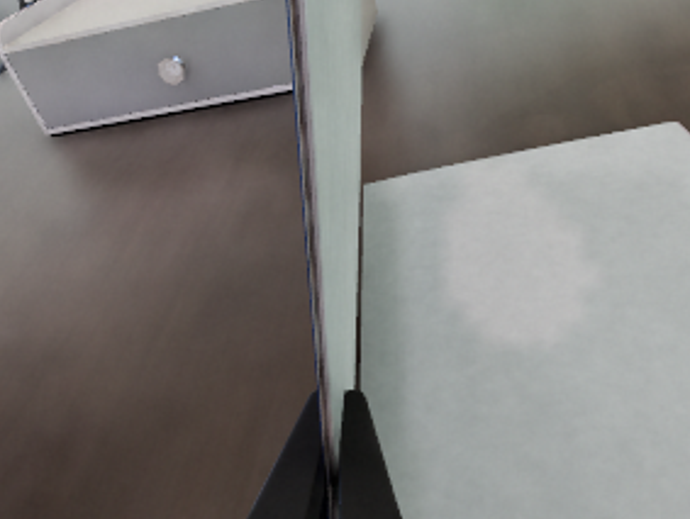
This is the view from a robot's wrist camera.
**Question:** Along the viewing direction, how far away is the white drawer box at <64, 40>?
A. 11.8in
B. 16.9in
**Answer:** B

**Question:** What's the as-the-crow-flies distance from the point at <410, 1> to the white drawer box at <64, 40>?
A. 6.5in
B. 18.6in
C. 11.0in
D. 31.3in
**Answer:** C

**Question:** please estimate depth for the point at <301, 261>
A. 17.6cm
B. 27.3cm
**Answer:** B

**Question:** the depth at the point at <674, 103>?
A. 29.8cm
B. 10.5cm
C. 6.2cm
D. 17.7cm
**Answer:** A

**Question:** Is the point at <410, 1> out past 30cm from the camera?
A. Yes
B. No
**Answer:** A

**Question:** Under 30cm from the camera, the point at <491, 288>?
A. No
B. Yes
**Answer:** B

